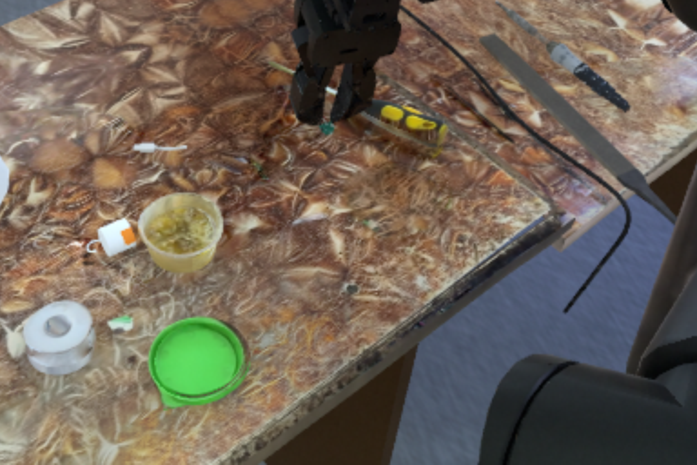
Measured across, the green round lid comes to eight centimetres.
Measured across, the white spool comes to six centimetres.
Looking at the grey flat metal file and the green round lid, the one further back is the grey flat metal file.
